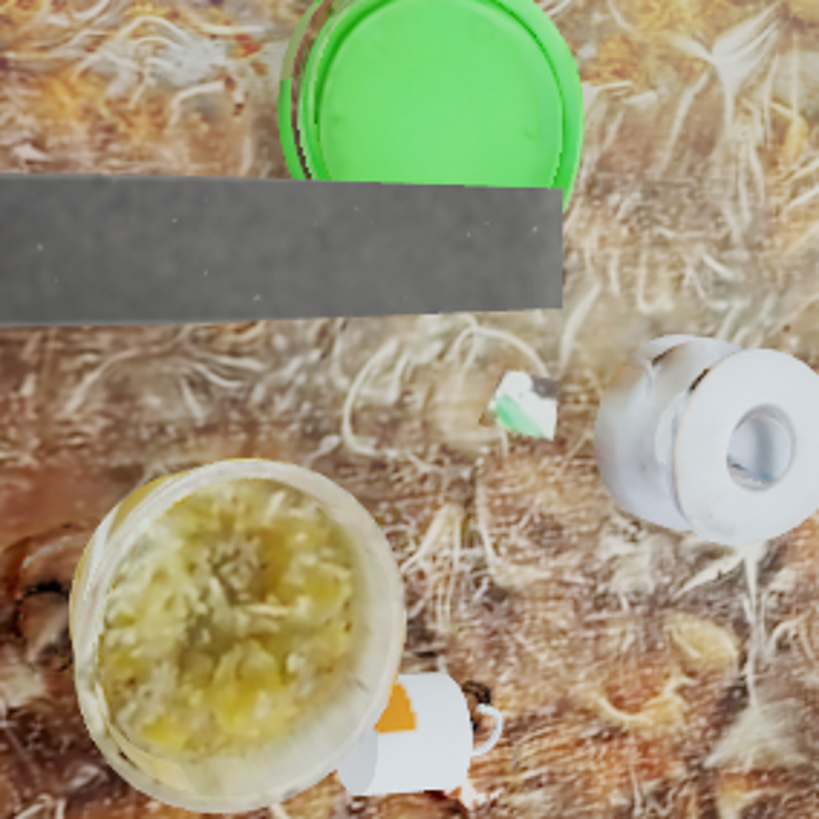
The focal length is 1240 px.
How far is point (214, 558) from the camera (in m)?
0.27
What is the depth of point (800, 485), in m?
0.31
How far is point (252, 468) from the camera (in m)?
0.25
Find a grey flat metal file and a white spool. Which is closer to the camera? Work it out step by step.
Grey flat metal file: at (451, 243), depth ≈ 21.7 cm
White spool: at (722, 454), depth ≈ 30.1 cm
Compare the depths: 21.7 < 30.1
Closer: grey flat metal file
